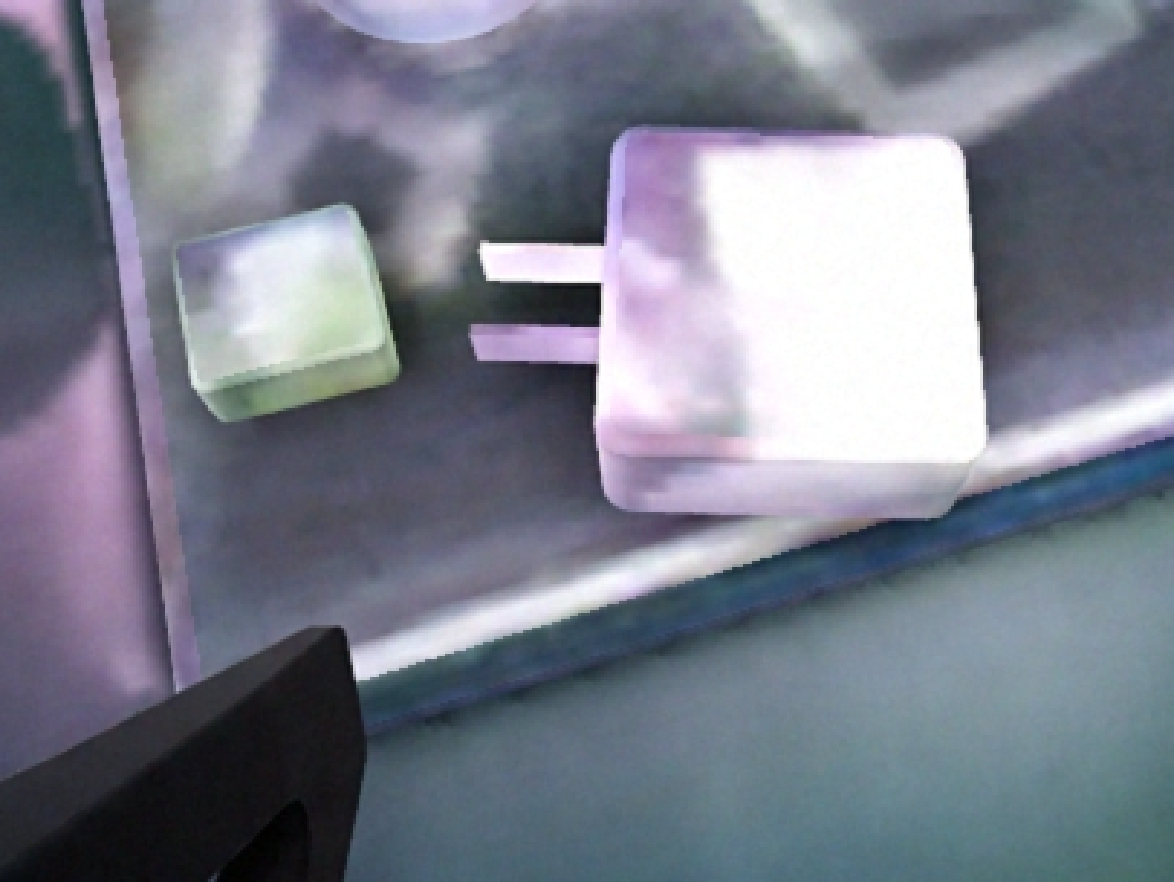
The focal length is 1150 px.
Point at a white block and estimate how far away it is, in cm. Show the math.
Location: (741, 319)
Endpoints: (724, 514), (733, 127)
Size in the image = √((733 − 724)² + (514 − 127)²) = 387 px
Real size ≈ 4.9 cm
Depth = focal length × real size / size in the image = 1150 × 4.9 / 387 = 14.6 cm
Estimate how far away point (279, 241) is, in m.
0.151
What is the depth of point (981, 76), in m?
0.175
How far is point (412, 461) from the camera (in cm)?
14.9
